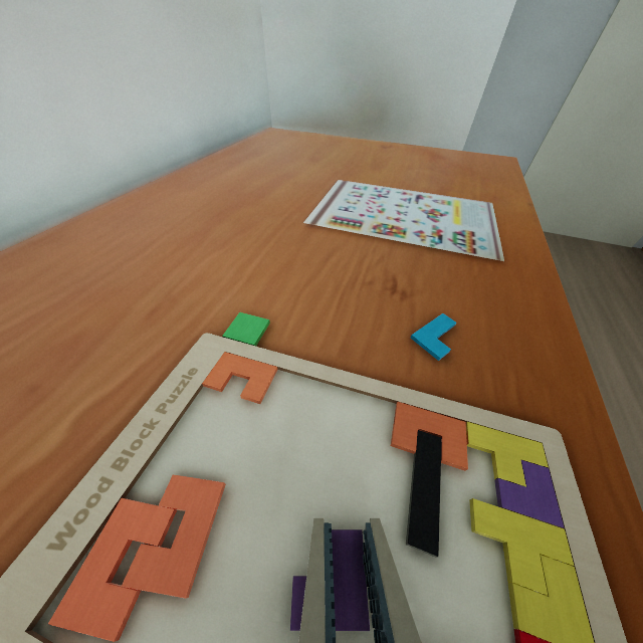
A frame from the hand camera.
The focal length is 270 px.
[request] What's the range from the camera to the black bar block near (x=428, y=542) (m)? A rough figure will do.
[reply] 0.13 metres
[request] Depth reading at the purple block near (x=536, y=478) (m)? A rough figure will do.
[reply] 0.15 metres
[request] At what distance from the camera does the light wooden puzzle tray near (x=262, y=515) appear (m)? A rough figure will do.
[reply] 0.14 metres
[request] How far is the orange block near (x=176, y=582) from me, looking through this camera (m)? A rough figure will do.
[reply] 0.12 metres
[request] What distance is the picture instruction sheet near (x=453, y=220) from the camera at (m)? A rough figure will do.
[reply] 0.38 metres
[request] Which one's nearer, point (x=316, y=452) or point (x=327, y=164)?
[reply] point (x=316, y=452)
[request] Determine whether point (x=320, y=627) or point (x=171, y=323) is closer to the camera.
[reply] point (x=320, y=627)
